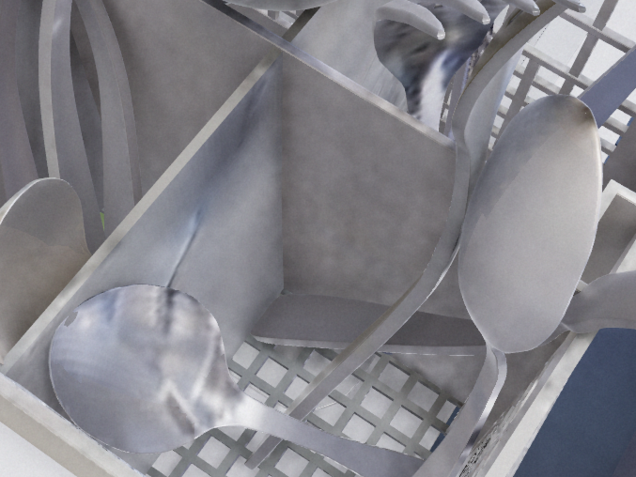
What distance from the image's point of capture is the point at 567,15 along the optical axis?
0.725 feet

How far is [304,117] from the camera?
0.609ft

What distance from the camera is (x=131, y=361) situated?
0.574 ft

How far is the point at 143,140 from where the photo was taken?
24.4cm

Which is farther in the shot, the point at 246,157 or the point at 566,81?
the point at 566,81

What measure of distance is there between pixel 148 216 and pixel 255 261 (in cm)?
7.4

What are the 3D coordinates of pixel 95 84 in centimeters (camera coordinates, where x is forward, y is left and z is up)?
(23.3, 4.9, 3.4)

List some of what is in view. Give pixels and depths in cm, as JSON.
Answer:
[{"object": "silver spoon", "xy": [547, 176], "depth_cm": 13.8}, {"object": "silver fork", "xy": [501, 49], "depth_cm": 12.5}]

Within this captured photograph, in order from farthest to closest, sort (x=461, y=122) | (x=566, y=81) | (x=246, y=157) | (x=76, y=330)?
(x=566, y=81), (x=246, y=157), (x=76, y=330), (x=461, y=122)

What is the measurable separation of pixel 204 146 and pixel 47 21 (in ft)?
0.133

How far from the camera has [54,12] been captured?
0.180m

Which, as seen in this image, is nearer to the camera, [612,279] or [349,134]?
[612,279]

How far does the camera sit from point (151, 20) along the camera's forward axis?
19.0 centimetres

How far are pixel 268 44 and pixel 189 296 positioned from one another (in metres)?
0.043

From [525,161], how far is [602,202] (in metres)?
0.023

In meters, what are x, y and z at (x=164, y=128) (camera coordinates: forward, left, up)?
(0.230, 0.033, 0.024)

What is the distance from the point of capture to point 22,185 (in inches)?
8.35

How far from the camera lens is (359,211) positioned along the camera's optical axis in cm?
20.4
